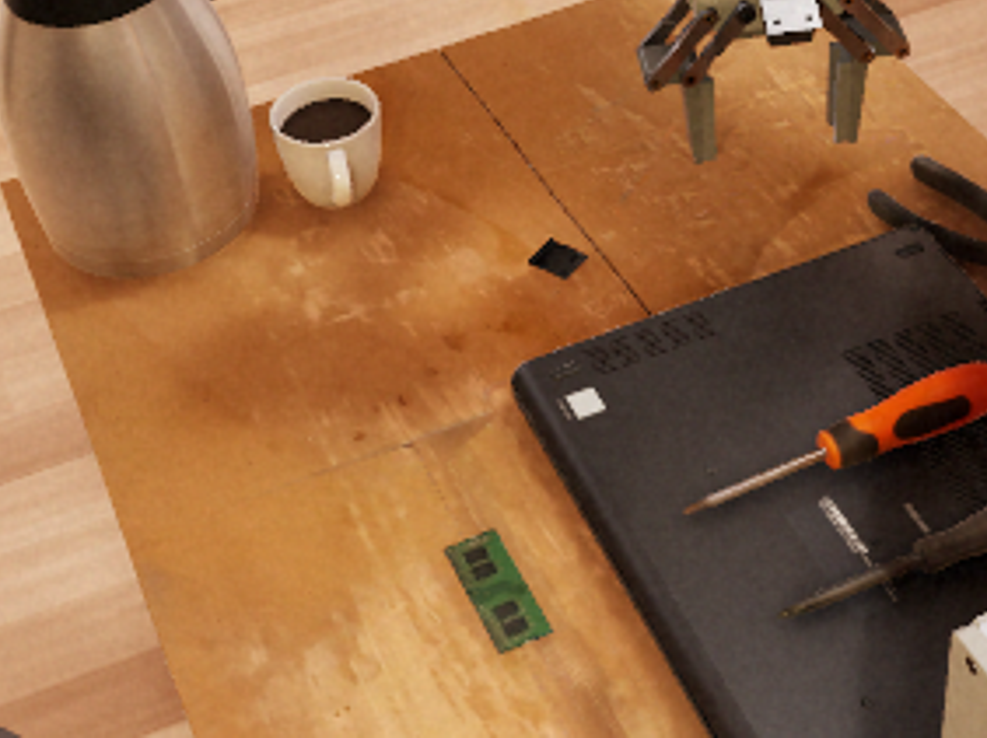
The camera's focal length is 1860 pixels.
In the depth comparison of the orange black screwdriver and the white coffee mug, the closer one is the orange black screwdriver.
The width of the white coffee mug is 6 cm.
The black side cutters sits 104 cm from the camera.
